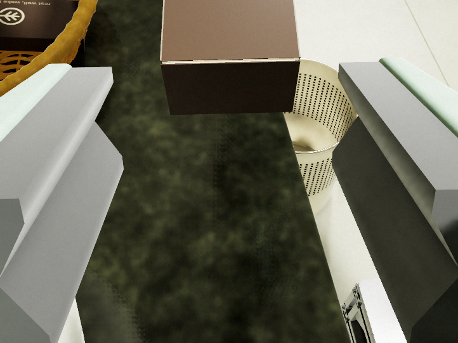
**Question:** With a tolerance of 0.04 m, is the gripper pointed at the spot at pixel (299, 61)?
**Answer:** Yes.

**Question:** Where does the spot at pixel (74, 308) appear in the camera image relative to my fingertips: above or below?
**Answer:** Below.

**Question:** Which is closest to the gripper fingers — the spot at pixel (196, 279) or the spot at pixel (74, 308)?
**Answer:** The spot at pixel (74, 308).

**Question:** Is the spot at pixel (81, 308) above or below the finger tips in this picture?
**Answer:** Below.

